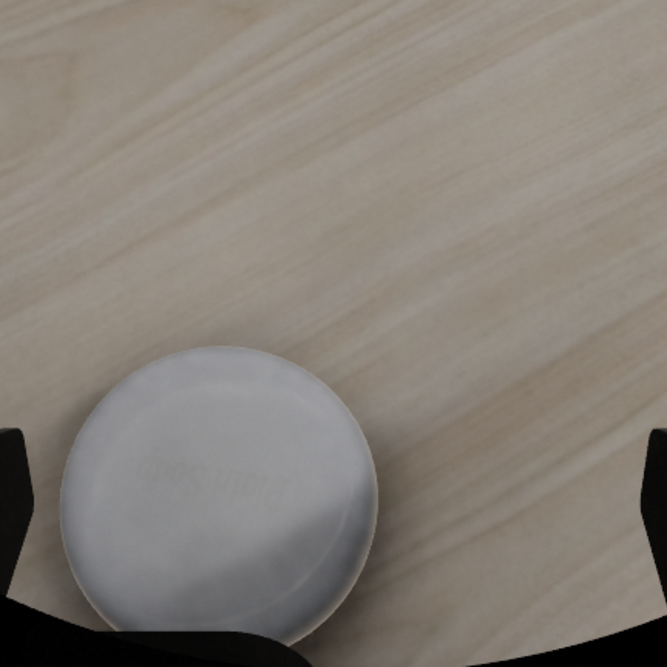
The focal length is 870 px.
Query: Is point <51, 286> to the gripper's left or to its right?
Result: left
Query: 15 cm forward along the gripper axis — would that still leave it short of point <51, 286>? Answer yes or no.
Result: no
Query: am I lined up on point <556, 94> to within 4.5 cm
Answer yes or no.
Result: no
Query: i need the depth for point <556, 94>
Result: roughly 24.8 cm
